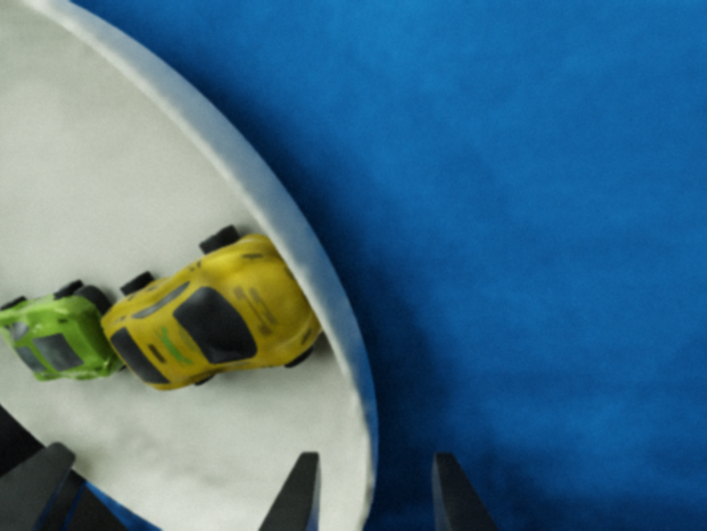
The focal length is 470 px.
How much is the distance from pixel <317, 202> to the green toy car @ <55, 329>?
a: 10.8 cm
b: 30.5 cm
c: 6.4 cm
d: 18.1 cm
Answer: a
How much is the distance from pixel <377, 197> to the yellow toy car @ <242, 283>?
a: 3.7 cm
b: 6.7 cm
Answer: a
How much is the distance from pixel <547, 490> to pixel <305, 121>?
a: 10.9 cm
b: 3.0 cm
c: 5.7 cm
d: 21.0 cm
Answer: a
How much is the distance from pixel <693, 507> to pixel <564, 441>? Measure in centimetres.
Answer: 2.9 cm
